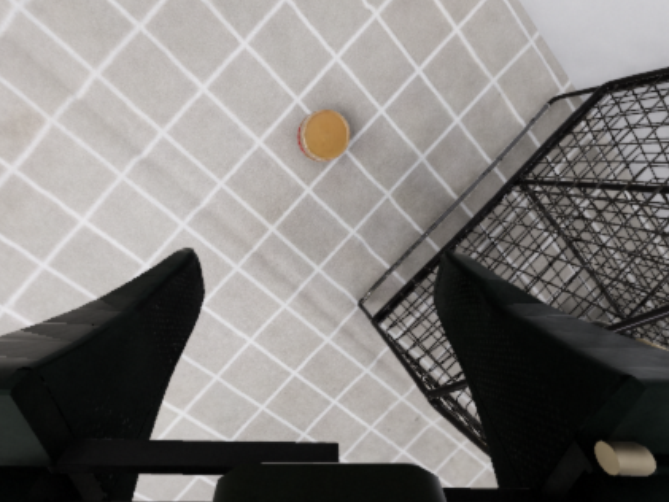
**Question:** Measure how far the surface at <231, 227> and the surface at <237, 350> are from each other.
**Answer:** Approximately 9.7 centimeters.

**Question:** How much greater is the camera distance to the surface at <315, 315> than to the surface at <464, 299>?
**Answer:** Approximately 16.2 centimeters.

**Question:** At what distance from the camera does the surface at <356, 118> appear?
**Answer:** Approximately 23.5 centimeters.

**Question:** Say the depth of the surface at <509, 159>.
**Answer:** Approximately 27.4 centimeters.

